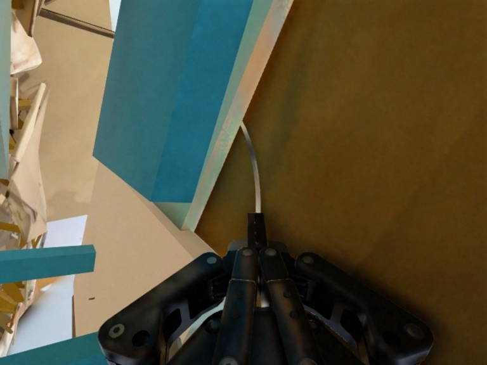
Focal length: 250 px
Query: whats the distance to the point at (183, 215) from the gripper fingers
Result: Approximately 0.090 m.
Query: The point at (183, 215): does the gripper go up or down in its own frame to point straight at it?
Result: For pointing at the point at (183, 215), the required vertical shift in the gripper's frame is down.
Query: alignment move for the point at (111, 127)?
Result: 0.175 m left and 0.031 m up should do it.
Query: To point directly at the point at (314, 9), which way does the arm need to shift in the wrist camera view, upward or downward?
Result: Up in the wrist-cam view.
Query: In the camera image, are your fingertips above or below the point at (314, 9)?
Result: In the camera image, the fingertips are below the point at (314, 9).
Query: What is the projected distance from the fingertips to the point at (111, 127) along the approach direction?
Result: 0.164 m forward.
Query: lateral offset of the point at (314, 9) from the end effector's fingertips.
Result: 0.039 m right to line up with the point at (314, 9).
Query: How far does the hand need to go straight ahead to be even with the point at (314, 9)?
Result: The point at (314, 9): 0.049 m.
